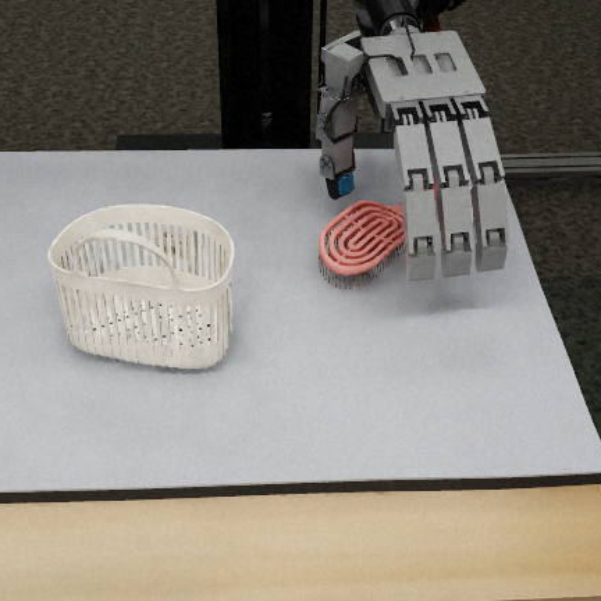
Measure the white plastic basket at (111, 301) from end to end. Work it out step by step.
True size ≈ 15.2 cm
Edges: (55, 282), (232, 288)
Size in pixels = sqrt((232 - 55)^2 + (288 - 282)^2) = 177 px
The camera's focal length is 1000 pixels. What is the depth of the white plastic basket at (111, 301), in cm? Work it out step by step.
Distance from the camera = focal length * true size / size in pixels = 1000 * 15.2 / 177 = 85.9 cm
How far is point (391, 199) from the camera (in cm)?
112.4
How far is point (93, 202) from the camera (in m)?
1.099
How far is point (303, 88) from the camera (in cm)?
152.9
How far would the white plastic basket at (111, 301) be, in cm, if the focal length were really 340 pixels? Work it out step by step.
Distance from the camera = focal length * true size / size in pixels = 340 * 15.2 / 177 = 29.2 cm
